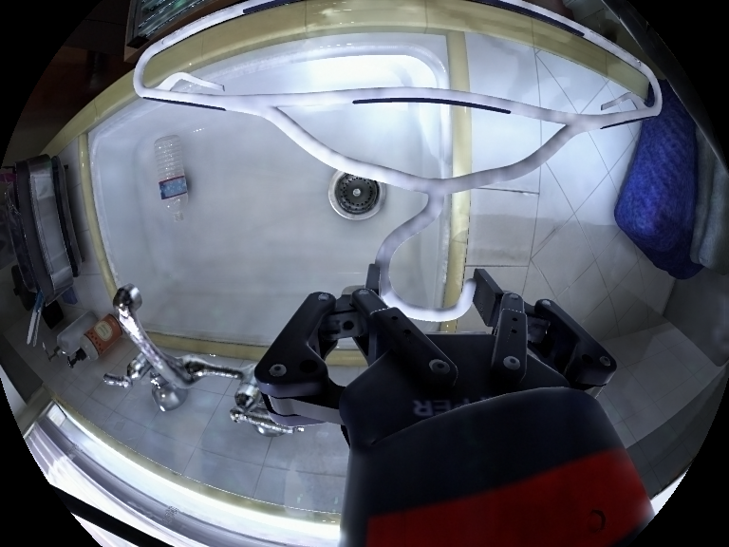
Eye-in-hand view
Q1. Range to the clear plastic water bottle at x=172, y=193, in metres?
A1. 0.427 m from the camera.

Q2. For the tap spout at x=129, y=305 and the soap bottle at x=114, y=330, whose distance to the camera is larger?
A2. It would be the soap bottle.

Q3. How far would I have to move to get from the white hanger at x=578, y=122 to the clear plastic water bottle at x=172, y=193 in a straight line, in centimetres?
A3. Around 63.2 cm.

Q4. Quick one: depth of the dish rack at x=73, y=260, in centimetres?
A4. The dish rack at x=73, y=260 sits about 34.4 cm away.

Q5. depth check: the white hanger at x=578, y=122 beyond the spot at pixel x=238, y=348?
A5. no

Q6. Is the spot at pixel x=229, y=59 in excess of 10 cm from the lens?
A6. yes

